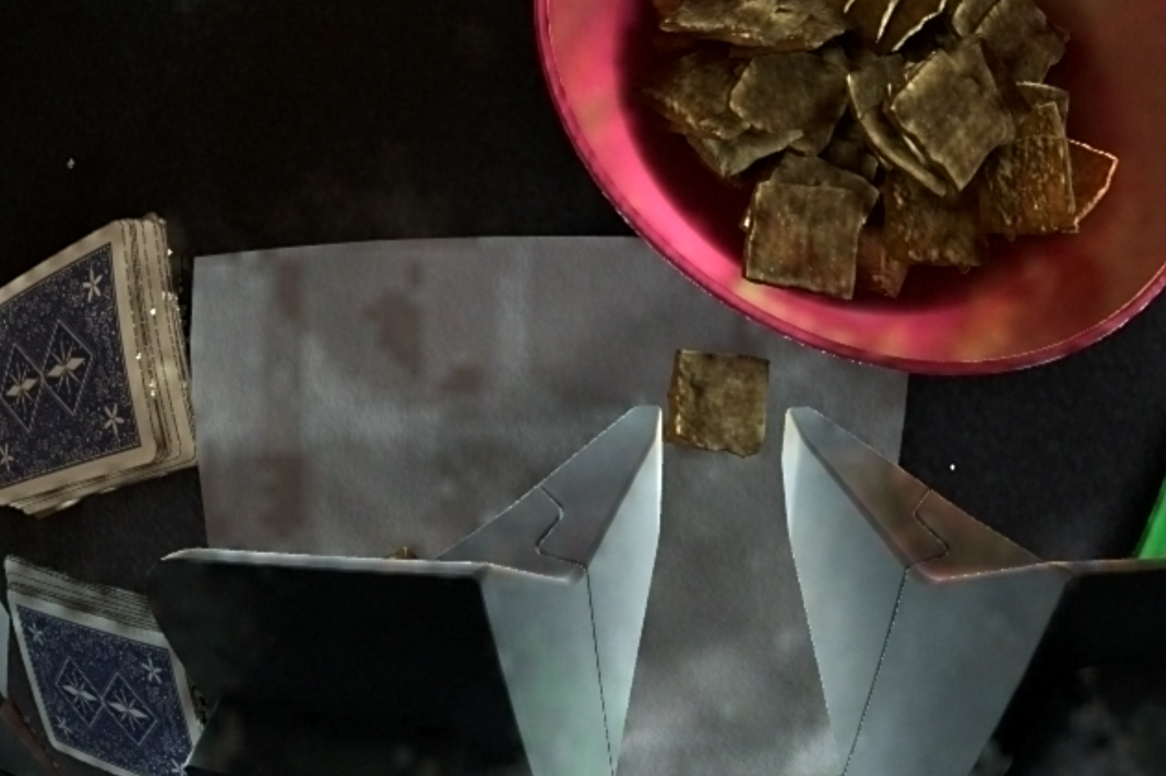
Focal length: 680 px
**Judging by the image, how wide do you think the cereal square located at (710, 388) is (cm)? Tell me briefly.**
For the cereal square located at (710, 388), the width is 2.0 cm.

